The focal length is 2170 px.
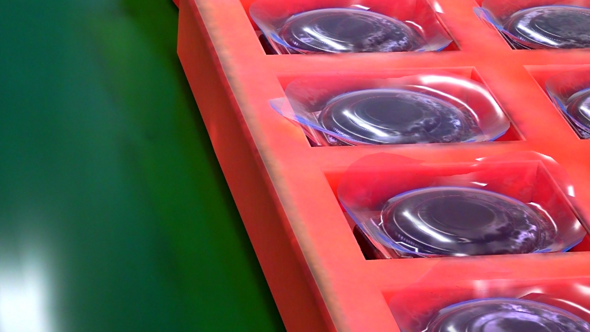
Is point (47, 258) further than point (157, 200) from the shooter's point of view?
No

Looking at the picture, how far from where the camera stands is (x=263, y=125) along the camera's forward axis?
2.110 ft

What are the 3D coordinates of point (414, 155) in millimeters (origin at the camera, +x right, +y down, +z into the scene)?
(35, -3, 630)

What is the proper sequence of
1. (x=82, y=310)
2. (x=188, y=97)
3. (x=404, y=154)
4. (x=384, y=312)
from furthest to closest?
(x=188, y=97) → (x=404, y=154) → (x=82, y=310) → (x=384, y=312)

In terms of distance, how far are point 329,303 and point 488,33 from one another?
203mm

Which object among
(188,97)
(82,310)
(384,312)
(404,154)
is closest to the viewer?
(384,312)

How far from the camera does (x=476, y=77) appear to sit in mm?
691

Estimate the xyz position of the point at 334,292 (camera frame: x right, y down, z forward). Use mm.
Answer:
(10, 32, 551)

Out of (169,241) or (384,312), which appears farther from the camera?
(169,241)

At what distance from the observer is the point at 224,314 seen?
594mm

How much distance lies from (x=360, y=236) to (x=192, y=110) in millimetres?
141

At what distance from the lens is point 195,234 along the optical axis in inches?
25.13

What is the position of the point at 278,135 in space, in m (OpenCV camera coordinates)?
(-0.005, -0.009, 0.638)

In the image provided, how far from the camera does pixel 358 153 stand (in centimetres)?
63.0

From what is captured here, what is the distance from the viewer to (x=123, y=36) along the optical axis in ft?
2.563

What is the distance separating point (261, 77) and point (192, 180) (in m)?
0.039

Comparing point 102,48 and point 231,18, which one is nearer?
point 231,18

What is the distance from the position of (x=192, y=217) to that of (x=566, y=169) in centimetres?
11.2

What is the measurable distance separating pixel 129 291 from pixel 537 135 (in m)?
0.135

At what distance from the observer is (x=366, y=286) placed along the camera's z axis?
0.555 metres

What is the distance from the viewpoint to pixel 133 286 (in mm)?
605

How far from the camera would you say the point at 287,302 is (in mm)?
583
